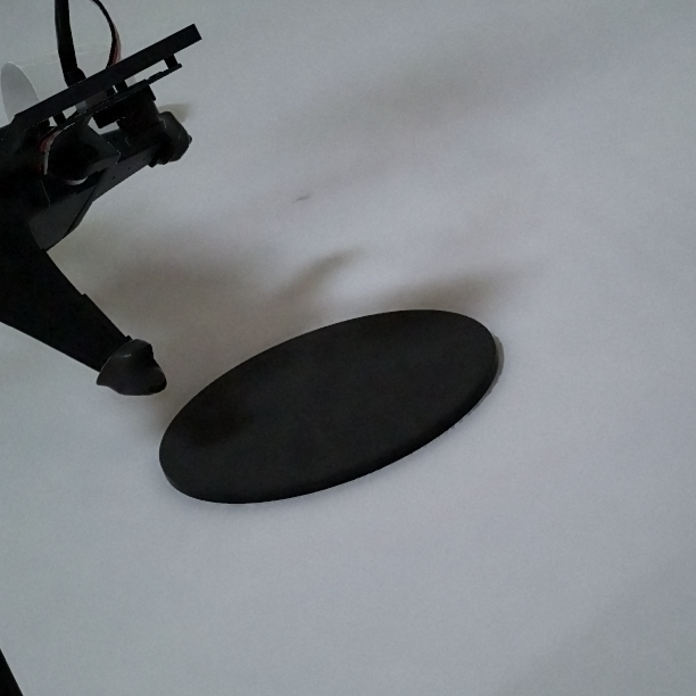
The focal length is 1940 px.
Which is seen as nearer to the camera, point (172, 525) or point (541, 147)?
point (172, 525)

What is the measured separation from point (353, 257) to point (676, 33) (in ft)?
0.74

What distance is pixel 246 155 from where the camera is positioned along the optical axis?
3.160 ft

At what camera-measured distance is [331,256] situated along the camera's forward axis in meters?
0.79

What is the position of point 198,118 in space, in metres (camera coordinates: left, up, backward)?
(0.081, 0.125, -1.055)

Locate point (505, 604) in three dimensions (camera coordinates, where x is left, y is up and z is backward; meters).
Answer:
(-0.042, -0.068, -0.513)

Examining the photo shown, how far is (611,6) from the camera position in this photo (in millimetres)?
986

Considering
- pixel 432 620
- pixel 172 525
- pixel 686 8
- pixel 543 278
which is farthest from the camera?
pixel 686 8

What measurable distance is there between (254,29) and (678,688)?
0.81 metres

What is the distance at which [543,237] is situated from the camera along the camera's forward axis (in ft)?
2.42

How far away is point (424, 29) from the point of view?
1.07m

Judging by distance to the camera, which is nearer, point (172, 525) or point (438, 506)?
point (438, 506)

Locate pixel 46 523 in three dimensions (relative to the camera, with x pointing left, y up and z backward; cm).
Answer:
(10.2, -5.9, -65.4)

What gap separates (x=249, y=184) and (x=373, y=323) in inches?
9.14

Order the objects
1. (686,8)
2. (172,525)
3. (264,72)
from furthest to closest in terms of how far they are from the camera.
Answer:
(264,72), (686,8), (172,525)

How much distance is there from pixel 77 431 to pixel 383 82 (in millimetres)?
349

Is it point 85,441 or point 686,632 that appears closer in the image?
point 686,632

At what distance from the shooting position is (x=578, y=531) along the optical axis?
0.53m

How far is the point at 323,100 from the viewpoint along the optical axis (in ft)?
3.30

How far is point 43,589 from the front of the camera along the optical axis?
24.04 inches

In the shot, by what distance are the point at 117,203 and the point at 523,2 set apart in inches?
9.96

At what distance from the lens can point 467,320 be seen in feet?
2.22

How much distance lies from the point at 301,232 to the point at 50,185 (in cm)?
19.6
